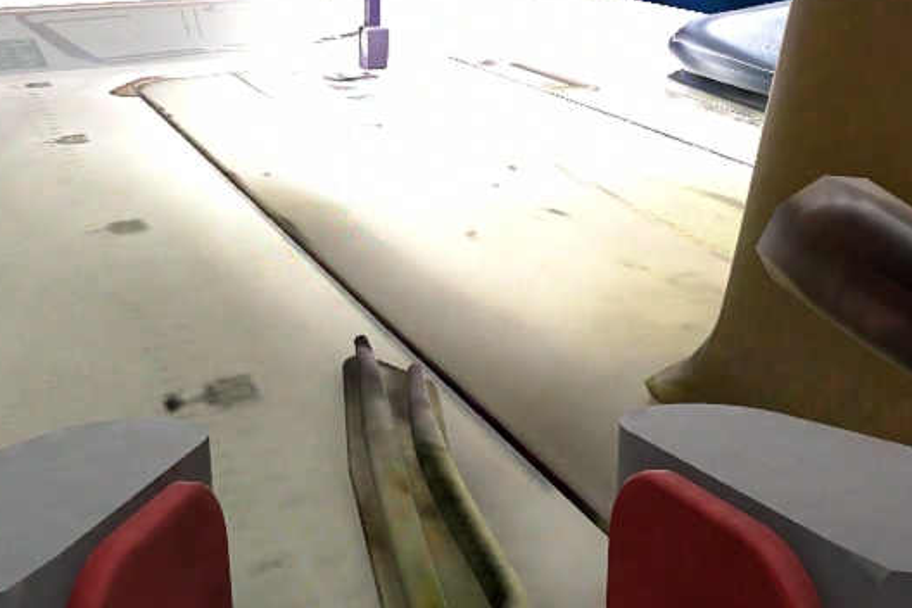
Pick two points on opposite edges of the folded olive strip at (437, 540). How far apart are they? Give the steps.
Actual span ≈ 2.0 cm
Edges: (369, 557), (490, 528)
Span in the image = √((490 - 369)² + (557 - 528)²) = 124 px
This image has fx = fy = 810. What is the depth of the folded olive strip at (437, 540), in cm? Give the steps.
Distance from the camera = focal length · actual span / span in the image = 810 · 2.0 / 124 = 13.1 cm
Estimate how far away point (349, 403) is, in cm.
16.5
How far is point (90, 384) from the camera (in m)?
0.176
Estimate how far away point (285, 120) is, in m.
0.350
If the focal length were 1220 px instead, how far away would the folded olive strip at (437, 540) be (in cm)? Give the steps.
Distance from the camera = focal length · actual span / span in the image = 1220 · 2.0 / 124 = 19.7 cm
